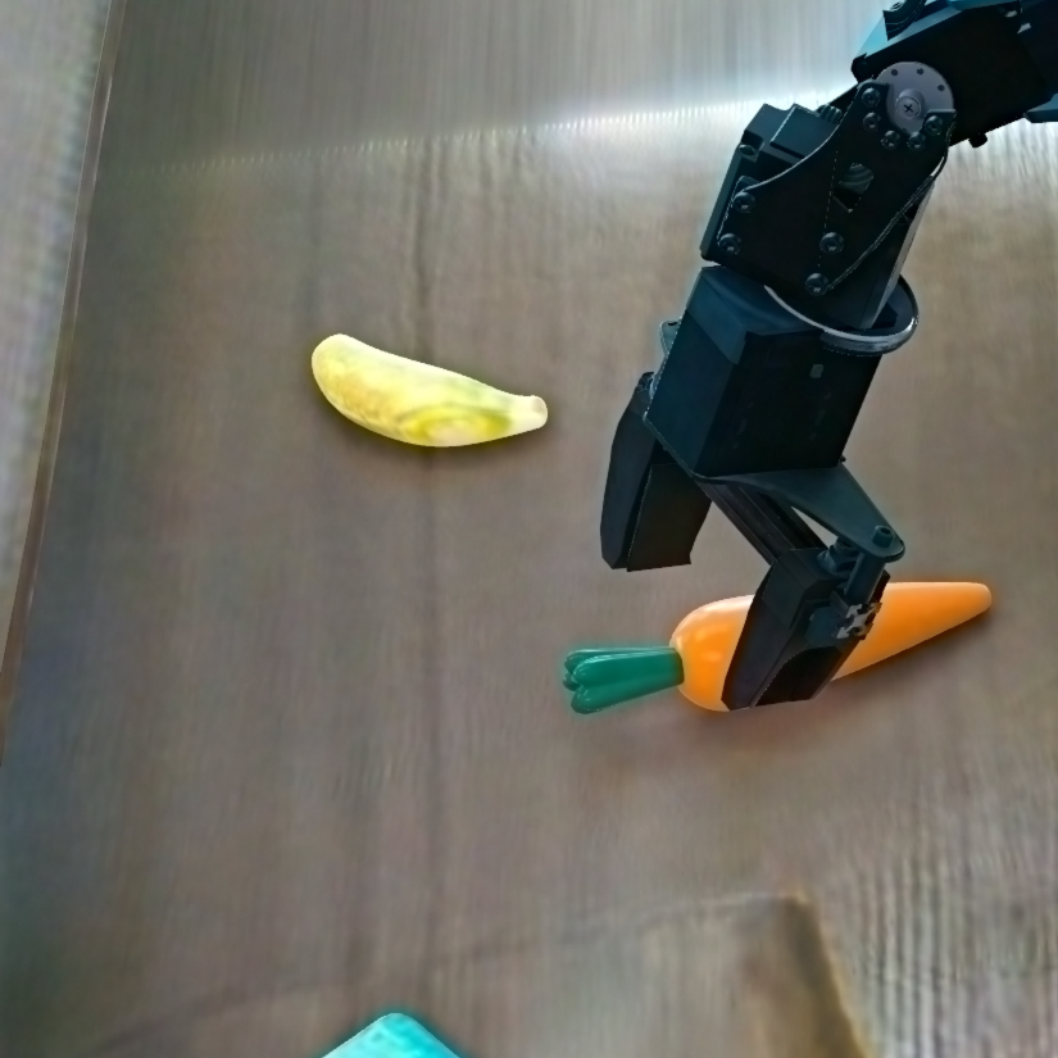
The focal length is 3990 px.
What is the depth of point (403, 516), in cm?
115.4
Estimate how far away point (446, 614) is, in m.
1.126
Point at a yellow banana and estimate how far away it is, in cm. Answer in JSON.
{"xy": [443, 404], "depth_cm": 115.9}
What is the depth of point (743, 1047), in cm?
101.5
